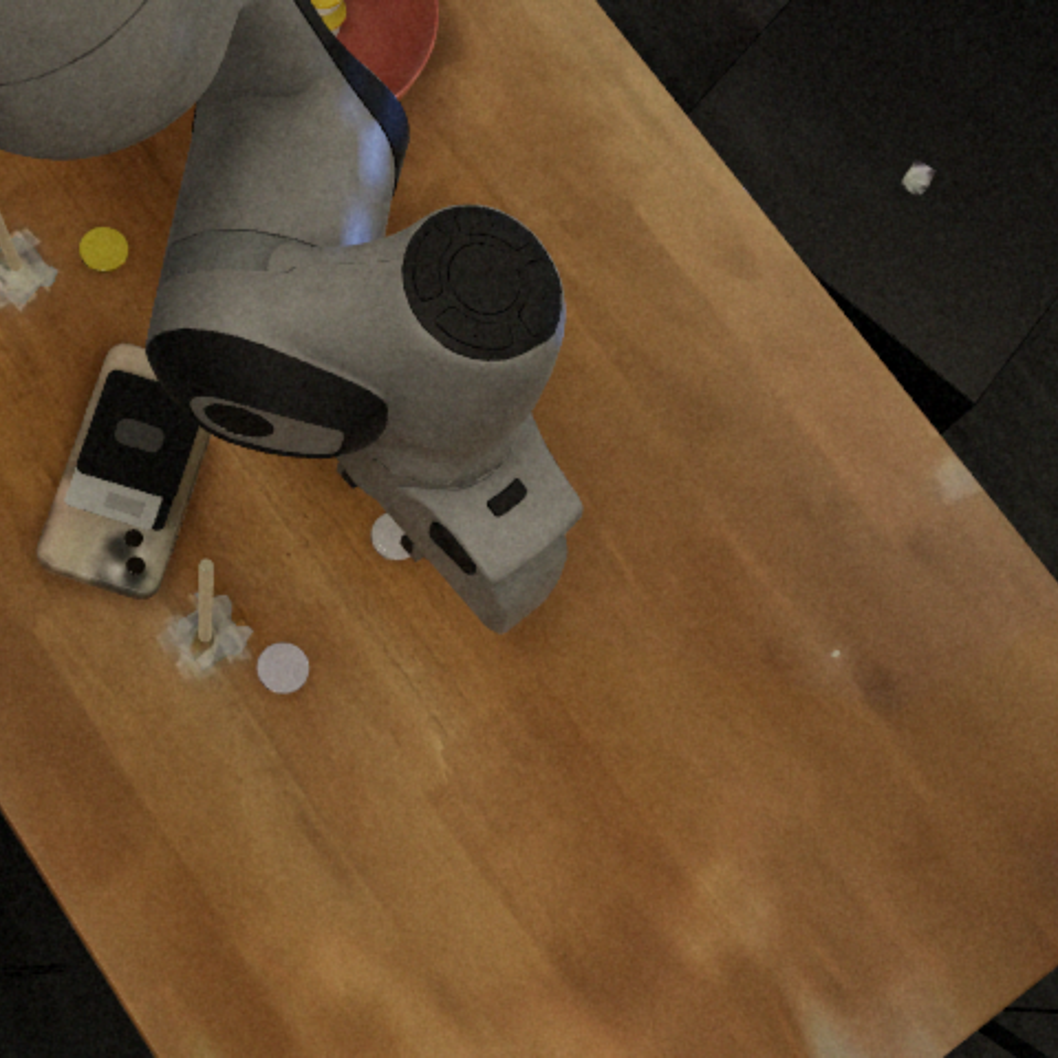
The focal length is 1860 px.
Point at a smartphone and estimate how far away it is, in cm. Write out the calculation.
Location: (100, 523)
Edge pixels: (70, 451), (191, 494)
Size in the image = √((191 - 70)² + (494 - 451)²) = 128 px
Physical size ≈ 7.3 cm
Depth = focal length · physical size / size in the image = 1860 · 7.3 / 128 = 106.1 cm
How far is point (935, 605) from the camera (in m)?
1.10
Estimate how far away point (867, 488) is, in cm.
112.0
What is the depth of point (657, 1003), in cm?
100.7
